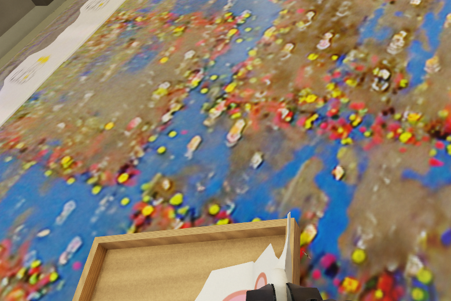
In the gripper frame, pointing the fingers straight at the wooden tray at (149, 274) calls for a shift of 12 cm to the left and 5 cm down.
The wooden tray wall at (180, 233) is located 22 cm from the end effector's fingertips.
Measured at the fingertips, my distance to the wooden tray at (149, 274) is 24 cm.
